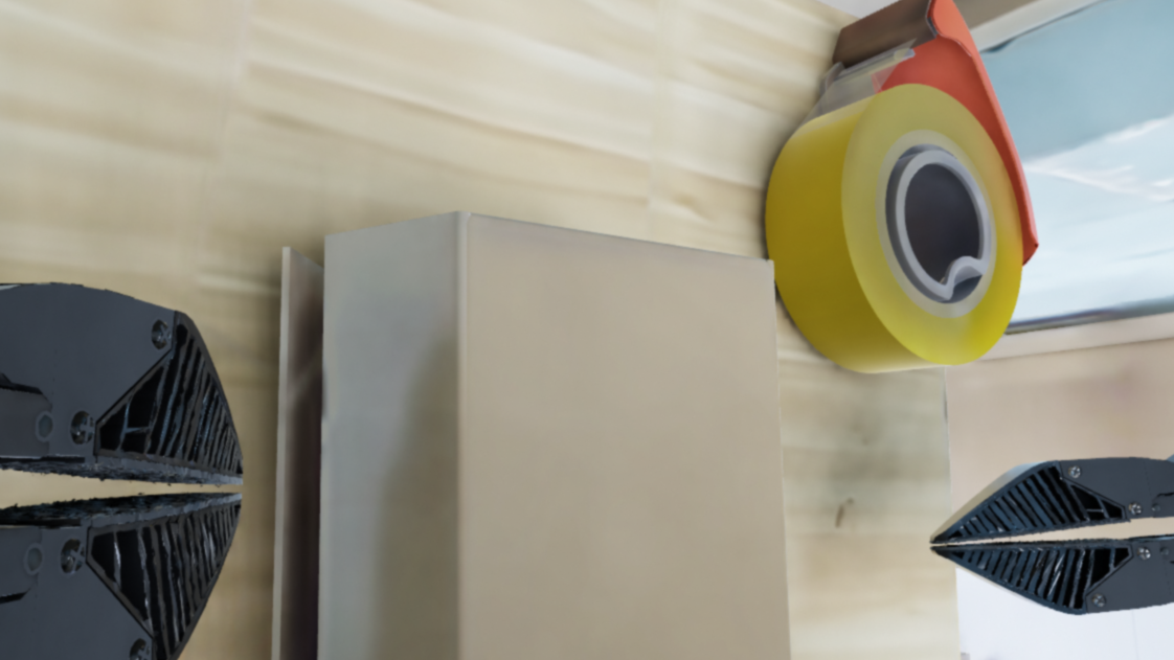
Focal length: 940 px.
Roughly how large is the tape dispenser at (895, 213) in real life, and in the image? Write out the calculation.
Real span ≈ 17.4 cm
Endpoints: (833, 49), (952, 364)
Apparent span = sqrt((952 - 833)^2 + (364 - 49)^2) = 337 px
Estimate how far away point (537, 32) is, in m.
0.388
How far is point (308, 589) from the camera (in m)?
0.290
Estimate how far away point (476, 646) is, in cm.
23.2
